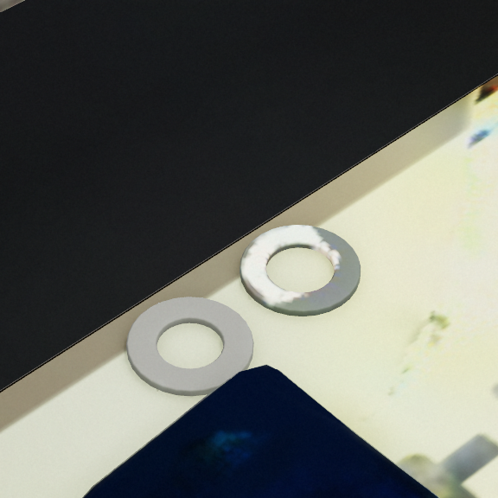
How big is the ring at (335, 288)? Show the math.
Real span ≈ 5.7 cm
Opposite edges: (239, 270), (360, 270)
Span in the image = 360 - 239 = 121 px
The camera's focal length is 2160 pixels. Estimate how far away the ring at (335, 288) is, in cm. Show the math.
Distance from the camera = focal length × real span / span in the image = 2160 × 5.7 / 121 = 101.8 cm
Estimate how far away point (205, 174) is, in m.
2.159
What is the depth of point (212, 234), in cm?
210.0
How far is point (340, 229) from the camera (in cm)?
104.6
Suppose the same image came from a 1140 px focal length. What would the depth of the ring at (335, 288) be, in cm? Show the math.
Distance from the camera = focal length × real span / span in the image = 1140 × 5.7 / 121 = 53.7 cm
